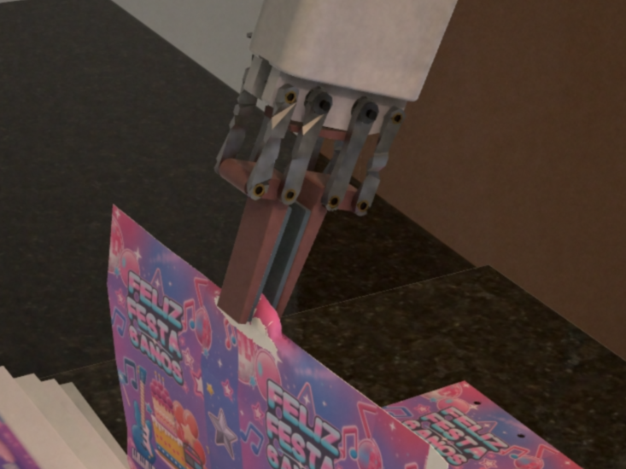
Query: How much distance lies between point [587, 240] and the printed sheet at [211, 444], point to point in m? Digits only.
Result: 1.8
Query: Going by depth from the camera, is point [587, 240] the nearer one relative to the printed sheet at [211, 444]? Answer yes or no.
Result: No
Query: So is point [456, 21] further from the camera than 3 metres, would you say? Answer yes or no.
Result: No
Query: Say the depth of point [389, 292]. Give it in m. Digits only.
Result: 1.3
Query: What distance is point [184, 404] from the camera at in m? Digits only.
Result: 0.9
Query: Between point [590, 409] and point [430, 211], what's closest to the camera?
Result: point [590, 409]
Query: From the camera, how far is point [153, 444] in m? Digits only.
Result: 1.0
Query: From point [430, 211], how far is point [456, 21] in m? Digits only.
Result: 0.3
